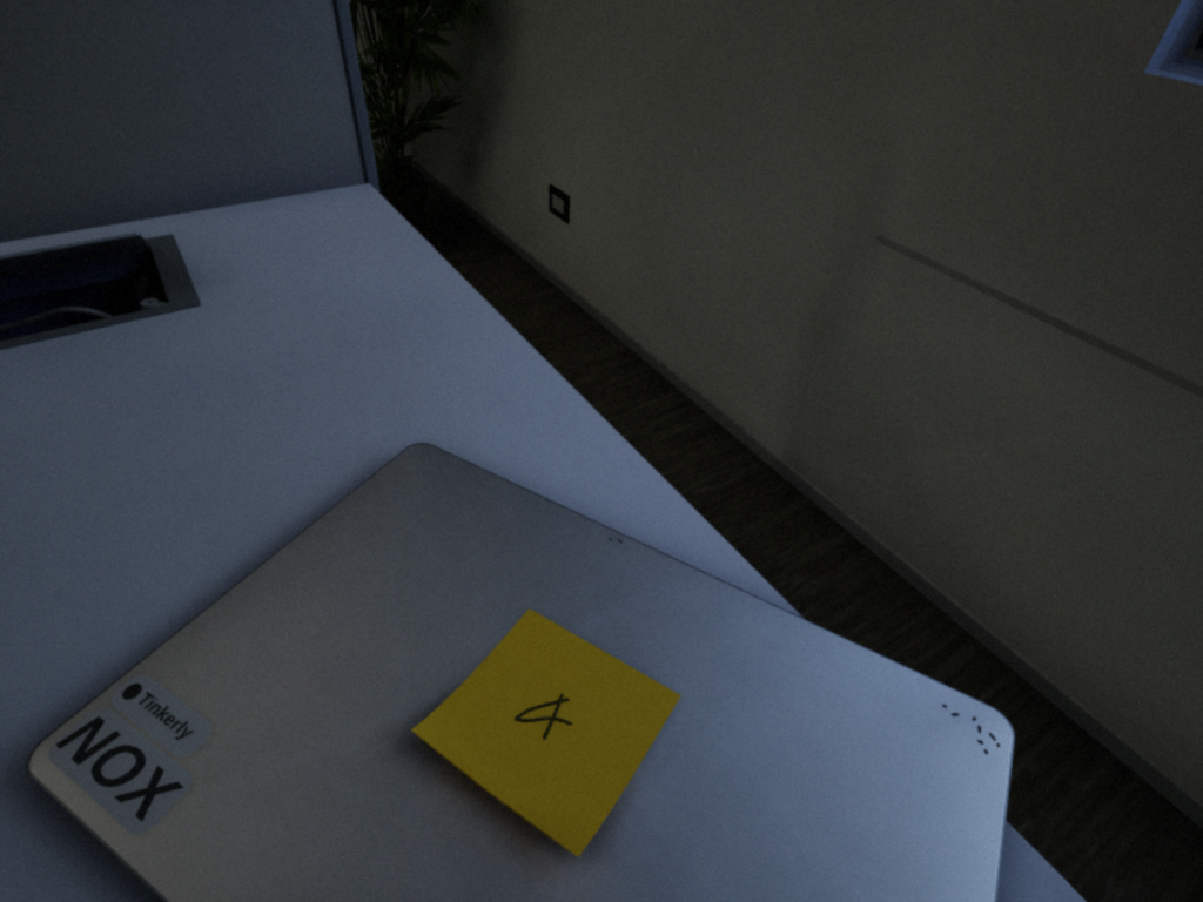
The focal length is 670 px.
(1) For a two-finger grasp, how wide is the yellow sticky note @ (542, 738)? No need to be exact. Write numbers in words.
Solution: eight centimetres
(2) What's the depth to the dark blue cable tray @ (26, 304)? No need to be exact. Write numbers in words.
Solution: fifty-eight centimetres
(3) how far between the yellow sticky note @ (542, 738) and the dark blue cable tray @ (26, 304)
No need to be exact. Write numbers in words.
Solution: sixty-two centimetres
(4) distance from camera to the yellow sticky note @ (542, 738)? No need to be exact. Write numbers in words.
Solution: twenty-six centimetres
